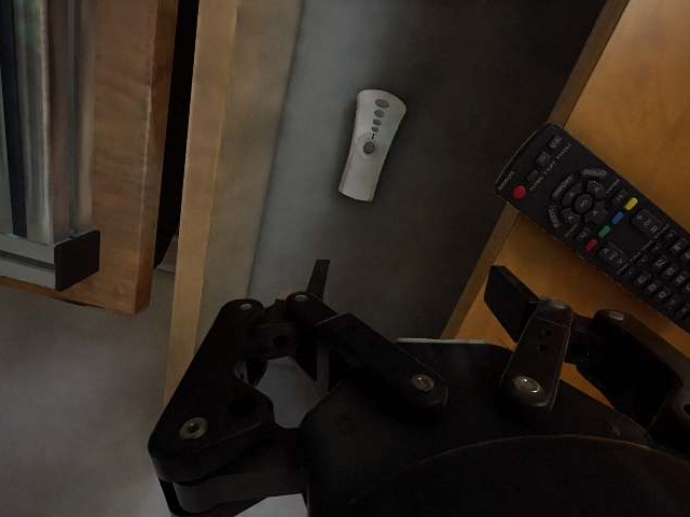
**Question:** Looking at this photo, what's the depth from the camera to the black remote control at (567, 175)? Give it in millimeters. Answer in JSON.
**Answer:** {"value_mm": 173}

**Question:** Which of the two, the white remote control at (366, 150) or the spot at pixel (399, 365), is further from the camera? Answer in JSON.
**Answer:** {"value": "white remote control at (366, 150)"}

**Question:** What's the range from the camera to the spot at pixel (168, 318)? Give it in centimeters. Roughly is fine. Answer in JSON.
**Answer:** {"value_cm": 74}

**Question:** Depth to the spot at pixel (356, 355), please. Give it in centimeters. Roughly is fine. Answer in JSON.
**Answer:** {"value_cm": 8}

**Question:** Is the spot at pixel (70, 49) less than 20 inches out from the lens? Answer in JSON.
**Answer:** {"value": true}

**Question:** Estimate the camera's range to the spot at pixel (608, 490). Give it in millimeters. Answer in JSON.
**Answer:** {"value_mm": 33}

